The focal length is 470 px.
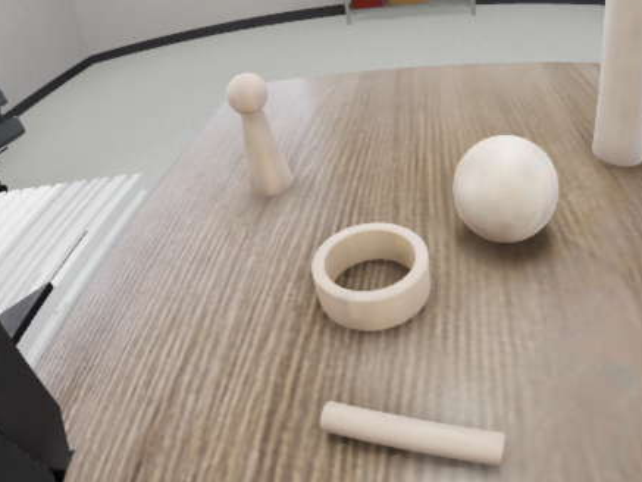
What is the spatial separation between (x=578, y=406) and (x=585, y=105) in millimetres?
218

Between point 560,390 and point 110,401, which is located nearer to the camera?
point 560,390

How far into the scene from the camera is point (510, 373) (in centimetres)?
13.1

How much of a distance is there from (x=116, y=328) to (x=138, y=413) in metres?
0.046

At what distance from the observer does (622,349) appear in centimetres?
12.6

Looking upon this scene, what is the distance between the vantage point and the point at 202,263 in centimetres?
20.3

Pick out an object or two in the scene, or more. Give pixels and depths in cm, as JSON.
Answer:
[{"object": "wooden ring", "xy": [331, 260], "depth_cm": 17.2}, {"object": "tall wooden cylinder", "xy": [638, 40], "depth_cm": 16.1}, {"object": "wooden ball", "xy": [487, 180], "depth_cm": 15.5}, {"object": "thin wooden dowel", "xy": [376, 425], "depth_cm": 11.8}]

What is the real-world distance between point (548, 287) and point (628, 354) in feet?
0.128

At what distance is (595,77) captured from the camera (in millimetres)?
293

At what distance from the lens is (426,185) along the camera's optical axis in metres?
0.218

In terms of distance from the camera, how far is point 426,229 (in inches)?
7.56

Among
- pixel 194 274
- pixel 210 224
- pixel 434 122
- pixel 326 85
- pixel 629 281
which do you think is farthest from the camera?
pixel 326 85

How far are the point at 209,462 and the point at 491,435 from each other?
0.080 metres

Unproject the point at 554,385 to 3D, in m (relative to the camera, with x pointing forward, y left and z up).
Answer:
(0.124, -0.068, -0.044)

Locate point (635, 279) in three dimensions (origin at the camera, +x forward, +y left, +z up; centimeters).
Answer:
(14.6, -11.4, -1.5)

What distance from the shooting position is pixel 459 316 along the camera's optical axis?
6.03 inches

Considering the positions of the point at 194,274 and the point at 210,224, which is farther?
the point at 210,224

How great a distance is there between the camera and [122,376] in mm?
159
